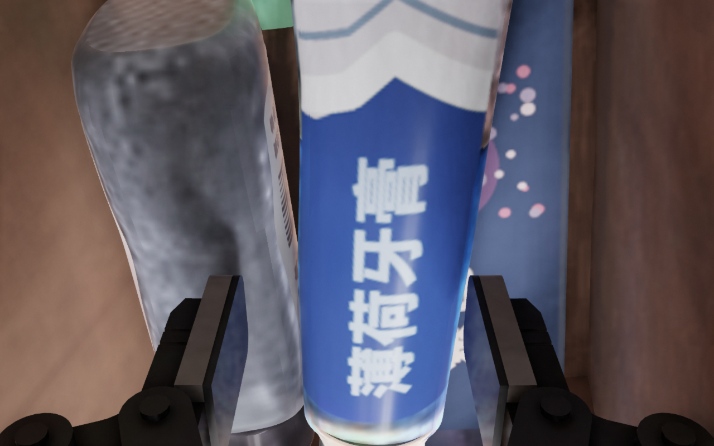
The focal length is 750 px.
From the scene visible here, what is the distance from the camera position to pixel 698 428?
121 mm

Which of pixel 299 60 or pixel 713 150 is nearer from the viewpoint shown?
pixel 713 150

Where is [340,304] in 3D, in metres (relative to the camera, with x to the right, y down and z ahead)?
(-0.004, 0.019, 0.176)

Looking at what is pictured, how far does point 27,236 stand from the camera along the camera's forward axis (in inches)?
6.54

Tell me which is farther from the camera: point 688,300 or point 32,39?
point 32,39

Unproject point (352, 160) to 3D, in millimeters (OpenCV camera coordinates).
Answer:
(-1, -14, 163)

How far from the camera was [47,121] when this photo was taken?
173mm

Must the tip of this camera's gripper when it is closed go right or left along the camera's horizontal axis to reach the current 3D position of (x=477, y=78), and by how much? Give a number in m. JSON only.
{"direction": "right", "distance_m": 0.026}

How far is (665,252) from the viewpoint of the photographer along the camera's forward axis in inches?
5.79

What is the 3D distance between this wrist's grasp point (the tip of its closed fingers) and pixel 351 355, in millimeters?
18

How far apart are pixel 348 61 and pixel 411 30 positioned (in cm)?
1.4

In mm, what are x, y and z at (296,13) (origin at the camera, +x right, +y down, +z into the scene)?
(-13, -44, 157)

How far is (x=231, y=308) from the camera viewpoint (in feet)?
0.496

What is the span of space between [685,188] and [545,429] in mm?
49

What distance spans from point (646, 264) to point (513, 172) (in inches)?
1.58

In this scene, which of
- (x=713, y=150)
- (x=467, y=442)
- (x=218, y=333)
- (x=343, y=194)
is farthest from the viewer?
(x=467, y=442)

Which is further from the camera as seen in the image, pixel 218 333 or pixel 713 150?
pixel 218 333

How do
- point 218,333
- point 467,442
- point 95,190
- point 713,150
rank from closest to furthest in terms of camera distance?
point 713,150 → point 218,333 → point 95,190 → point 467,442

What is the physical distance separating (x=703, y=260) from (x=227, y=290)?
0.091 meters

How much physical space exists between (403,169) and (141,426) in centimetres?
7.5

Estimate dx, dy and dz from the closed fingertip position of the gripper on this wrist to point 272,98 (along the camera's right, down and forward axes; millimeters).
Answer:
(-19, -50, 9)

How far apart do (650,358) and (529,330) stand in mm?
33

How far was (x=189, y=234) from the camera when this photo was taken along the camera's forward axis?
16.6 cm

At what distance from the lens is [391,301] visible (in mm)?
173

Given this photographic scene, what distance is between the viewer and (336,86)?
15.8 centimetres

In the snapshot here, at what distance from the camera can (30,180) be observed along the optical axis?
0.168 meters

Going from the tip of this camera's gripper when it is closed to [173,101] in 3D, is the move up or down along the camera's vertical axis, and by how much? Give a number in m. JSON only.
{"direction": "up", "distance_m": 0.045}
